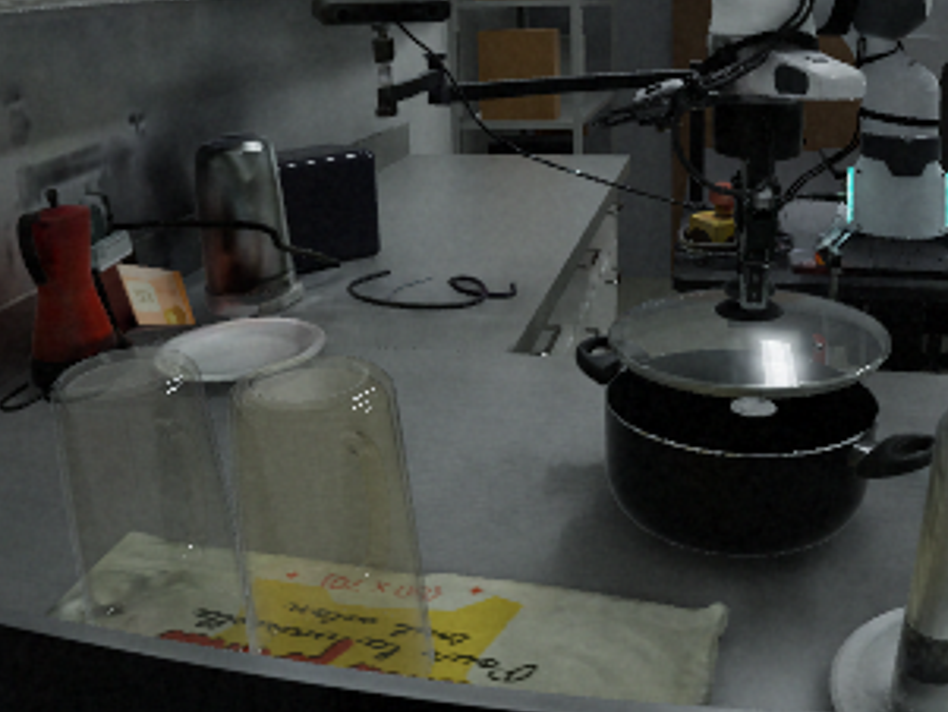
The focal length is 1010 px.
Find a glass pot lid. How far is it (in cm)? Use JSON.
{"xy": [810, 351], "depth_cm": 77.4}
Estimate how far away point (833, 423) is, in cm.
93.3
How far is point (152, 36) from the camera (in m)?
1.570
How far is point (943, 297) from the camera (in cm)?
122.1
